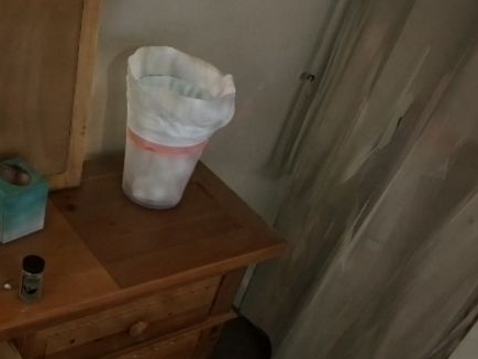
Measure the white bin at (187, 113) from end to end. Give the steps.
Physical span ≈ 37.0 cm
Endpoints: (176, 204), (182, 52)
Apparent span = √((182 − 176)² + (204 − 52)²) = 152 px
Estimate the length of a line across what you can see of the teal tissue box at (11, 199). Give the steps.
Physical span ≈ 18.6 cm
Endpoints: (9, 242), (13, 158)
Apparent span = √((13 − 9)² + (242 − 158)²) = 84 px
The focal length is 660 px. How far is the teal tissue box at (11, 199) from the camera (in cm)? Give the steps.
Depth = focal length × physical span / apparent span = 660 × 18.6 / 84 = 146.1 cm
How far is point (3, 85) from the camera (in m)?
1.397
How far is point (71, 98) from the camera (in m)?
1.508
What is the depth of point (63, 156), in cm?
159.1
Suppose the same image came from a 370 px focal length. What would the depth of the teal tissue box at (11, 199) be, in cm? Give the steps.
Depth = focal length × physical span / apparent span = 370 × 18.6 / 84 = 81.9 cm
